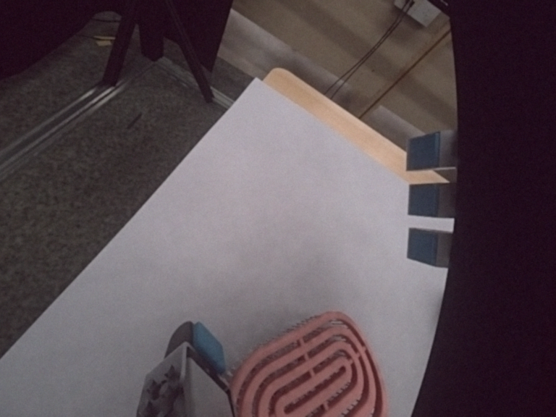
Taking depth into account, what's the distance between the spot at pixel (394, 229) and the pink hairbrush at (352, 370) in cm? Use a full sentence.
Answer: In the real scene, the spot at pixel (394, 229) and the pink hairbrush at (352, 370) are separated by 18.1cm, point to point.
Which lies at a shorter distance from the camera: the spot at pixel (8, 53) or the pink hairbrush at (352, 370)? Use a full sentence.
Answer: Between the spot at pixel (8, 53) and the pink hairbrush at (352, 370), the one that comes first in depth is the pink hairbrush at (352, 370).
Depth estimate for the spot at pixel (11, 187), please. (in cm) Use a full sentence.
Answer: In camera coordinates, the spot at pixel (11, 187) has a depth of 58.7cm.
Relative to the camera, is the spot at pixel (394, 229) nearer than the spot at pixel (51, 326)?
Answer: no
